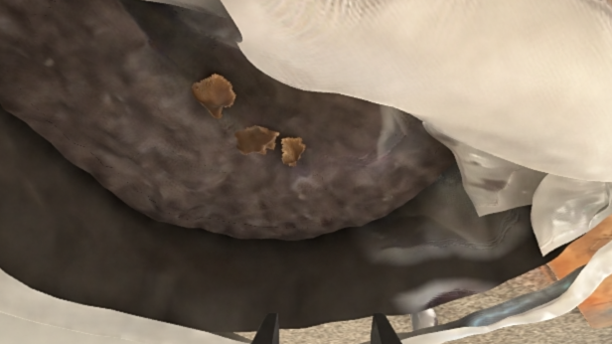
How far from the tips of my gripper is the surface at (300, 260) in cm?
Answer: 8.8 centimeters
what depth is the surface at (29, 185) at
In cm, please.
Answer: 14.0 centimeters
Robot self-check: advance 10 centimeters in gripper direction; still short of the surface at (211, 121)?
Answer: no
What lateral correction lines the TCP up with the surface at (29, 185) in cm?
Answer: left by 10.7 centimeters
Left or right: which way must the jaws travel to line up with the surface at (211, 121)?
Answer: left
